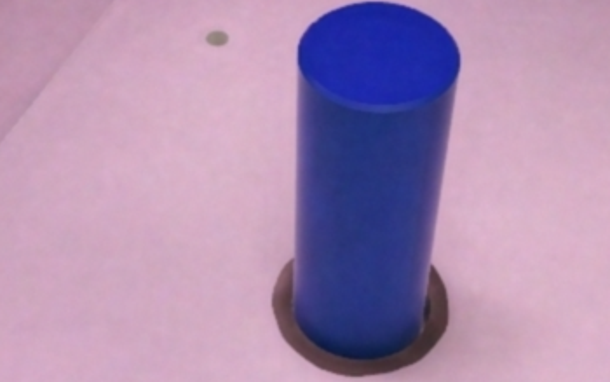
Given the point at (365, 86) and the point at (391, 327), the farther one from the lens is the point at (391, 327).
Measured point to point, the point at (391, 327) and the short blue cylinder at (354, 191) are 2.5 cm apart.
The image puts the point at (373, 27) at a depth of 13.0 cm.
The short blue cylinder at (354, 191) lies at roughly 13.1 cm from the camera.
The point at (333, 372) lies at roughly 15.1 cm from the camera.
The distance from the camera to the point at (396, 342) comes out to 15.3 cm.
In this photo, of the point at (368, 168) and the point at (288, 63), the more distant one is the point at (288, 63).
